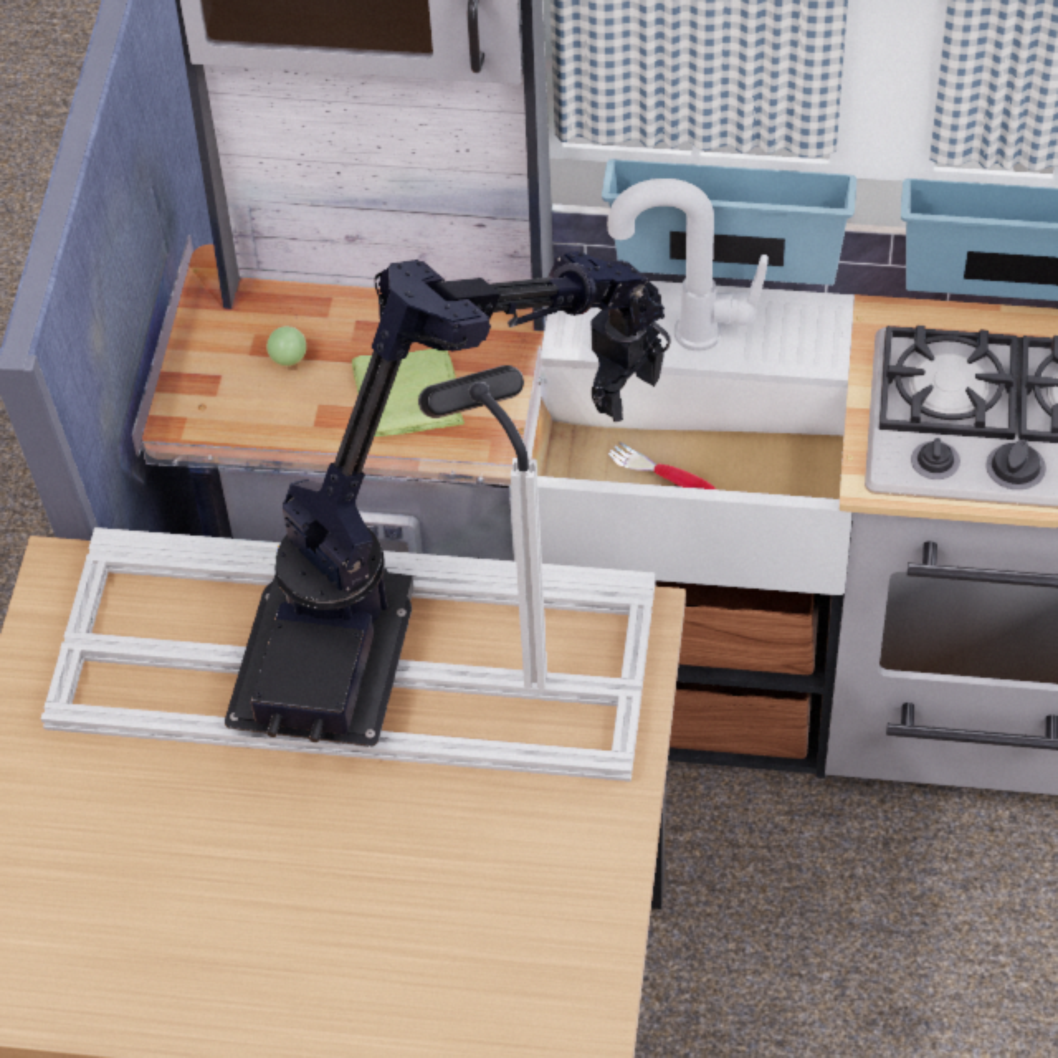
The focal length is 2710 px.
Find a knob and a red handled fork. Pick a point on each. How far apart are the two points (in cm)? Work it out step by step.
Knob: at (1014, 468), depth ≈ 267.0 cm
Red handled fork: at (685, 481), depth ≈ 282.8 cm
Gap across the image ≈ 31.6 cm
Depth gap = 282.8 − 267.0 = 15.8 cm
Straight-line distance = √(gap across the image² + depth gap²) = √(31.6² + 15.8²) = 35.3 cm
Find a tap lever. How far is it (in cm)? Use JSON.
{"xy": [738, 308], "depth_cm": 278.2}
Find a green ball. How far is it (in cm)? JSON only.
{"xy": [281, 349], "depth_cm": 279.7}
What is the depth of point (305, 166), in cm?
275.8
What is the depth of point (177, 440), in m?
2.771
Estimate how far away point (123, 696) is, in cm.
259.2
